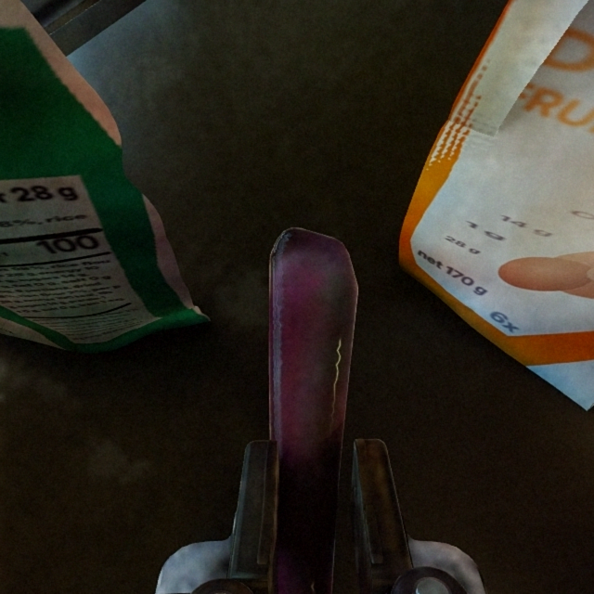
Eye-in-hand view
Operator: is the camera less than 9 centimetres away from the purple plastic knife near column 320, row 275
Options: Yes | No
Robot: No
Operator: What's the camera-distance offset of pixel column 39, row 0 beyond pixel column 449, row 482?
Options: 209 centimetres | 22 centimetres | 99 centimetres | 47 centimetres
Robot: 47 centimetres
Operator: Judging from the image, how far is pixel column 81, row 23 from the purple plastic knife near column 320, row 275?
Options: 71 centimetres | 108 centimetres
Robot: 71 centimetres
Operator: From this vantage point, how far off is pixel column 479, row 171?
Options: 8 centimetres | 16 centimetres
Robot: 16 centimetres
